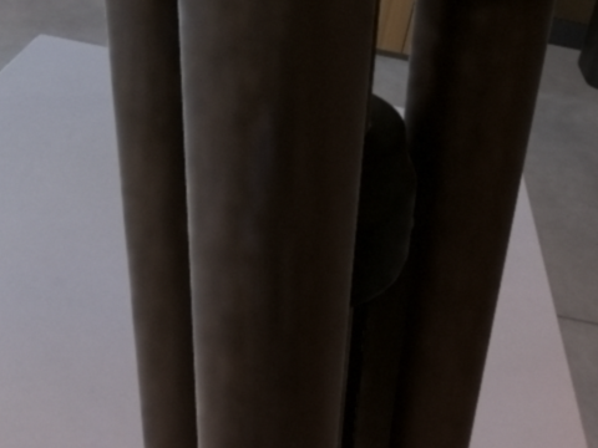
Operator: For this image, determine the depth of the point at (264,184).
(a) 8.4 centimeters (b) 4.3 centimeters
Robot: a
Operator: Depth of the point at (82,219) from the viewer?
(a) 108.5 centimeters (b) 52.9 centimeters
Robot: b
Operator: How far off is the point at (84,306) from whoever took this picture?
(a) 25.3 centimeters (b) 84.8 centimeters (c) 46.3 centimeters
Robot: c
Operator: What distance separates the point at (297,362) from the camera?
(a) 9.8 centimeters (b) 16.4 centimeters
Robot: a
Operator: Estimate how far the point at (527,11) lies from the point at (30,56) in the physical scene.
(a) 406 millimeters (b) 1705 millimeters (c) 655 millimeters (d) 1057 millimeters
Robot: c
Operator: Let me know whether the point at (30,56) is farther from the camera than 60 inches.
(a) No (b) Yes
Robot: a
